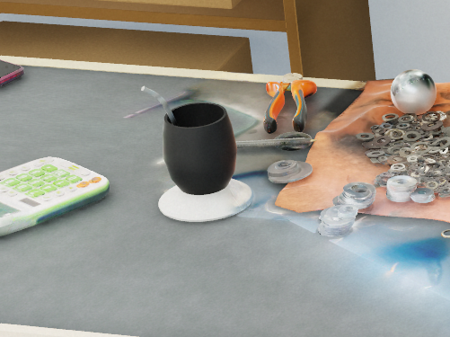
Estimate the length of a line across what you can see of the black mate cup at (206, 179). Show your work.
Actual span ≈ 14.1 cm
Edge pixels: (206, 102), (206, 221)
Span in pixels = 221 - 102 = 119 px
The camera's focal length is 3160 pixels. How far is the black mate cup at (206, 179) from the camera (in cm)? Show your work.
Depth = focal length · actual span / span in pixels = 3160 · 14.1 / 119 = 374.4 cm
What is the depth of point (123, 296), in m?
3.491
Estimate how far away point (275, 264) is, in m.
3.536
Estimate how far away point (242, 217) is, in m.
3.650
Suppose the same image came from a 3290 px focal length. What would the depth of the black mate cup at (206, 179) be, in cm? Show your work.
Depth = focal length · actual span / span in pixels = 3290 · 14.1 / 119 = 389.8 cm
